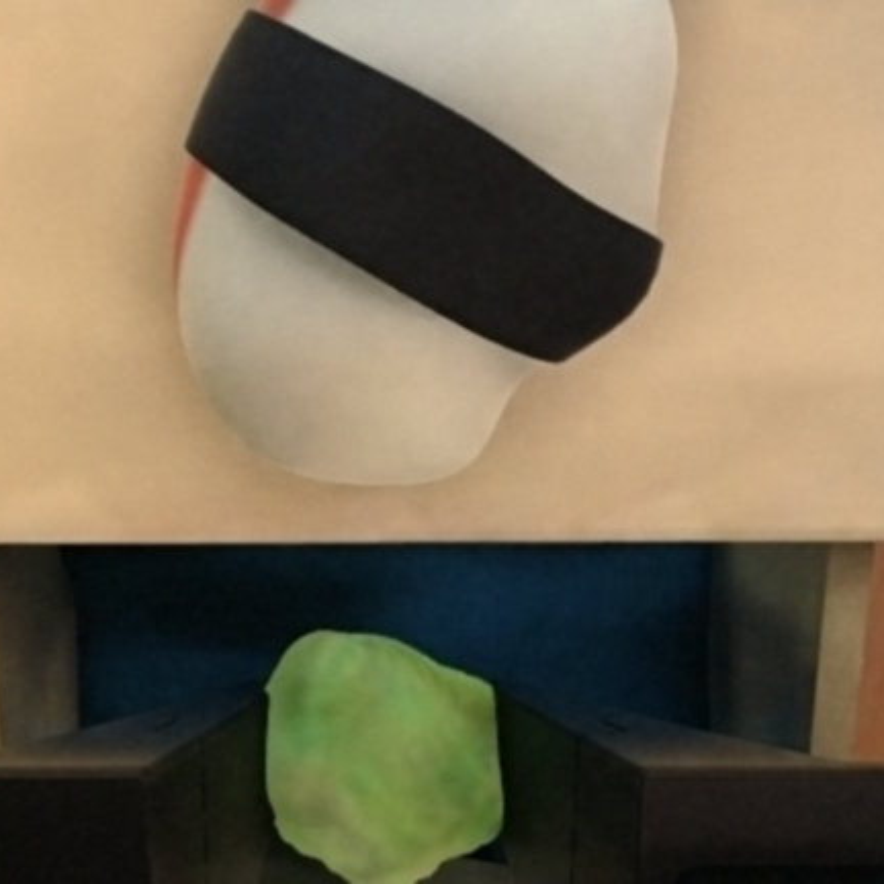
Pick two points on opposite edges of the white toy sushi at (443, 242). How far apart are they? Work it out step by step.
Actual span ≈ 4.0 cm
Endpoints: (171, 242), (662, 242)
Span in the image = 662 − 171 = 491 px
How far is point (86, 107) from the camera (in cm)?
14.5
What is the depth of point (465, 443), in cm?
12.2
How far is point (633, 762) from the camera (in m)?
0.132
